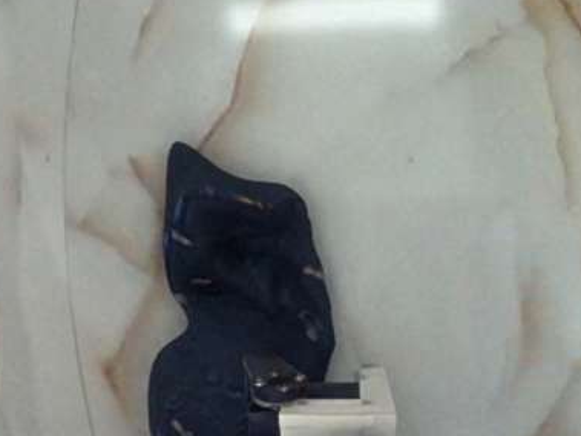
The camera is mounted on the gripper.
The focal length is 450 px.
- camera to point (x=83, y=280) distance pls
Tell me briefly.
- About 249 millimeters from the camera.
- Please report the distance between the lens and point (x=150, y=301). Answer in a sentence.
- It's 243 millimeters away.
- So how far away from us is point (x=347, y=194) in this picture? Tell me briefly.
- Depth: 231 millimeters.
- Checking: how far is point (x=544, y=160) from point (x=150, y=301)? Tell me briefly.
- Best guess: 232 millimeters.
- Find the distance between point (x=367, y=280) and the camera. Answer in a sentence.
- Its depth is about 228 millimeters.
- what is distance of point (x=215, y=75) to the camera
Tell me briefly.
- Looks like 242 millimeters.
